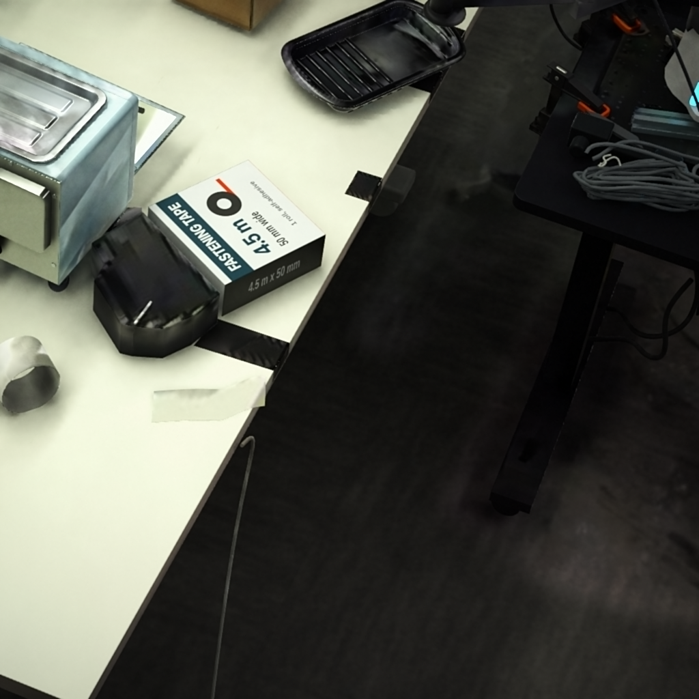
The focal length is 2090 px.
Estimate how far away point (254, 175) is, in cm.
264.8
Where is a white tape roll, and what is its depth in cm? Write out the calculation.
Position in the image: (38, 378)
Edge pixels: (30, 336), (30, 410)
Apparent size = 410 − 336 = 74 px
Actual size ≈ 8.9 cm
Depth = focal length × actual size ÷ apparent size = 2090 × 8.9 ÷ 74 = 251.4 cm
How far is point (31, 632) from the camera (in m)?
2.230
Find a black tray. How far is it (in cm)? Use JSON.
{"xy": [380, 61], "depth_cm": 290.7}
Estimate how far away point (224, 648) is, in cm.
315.7
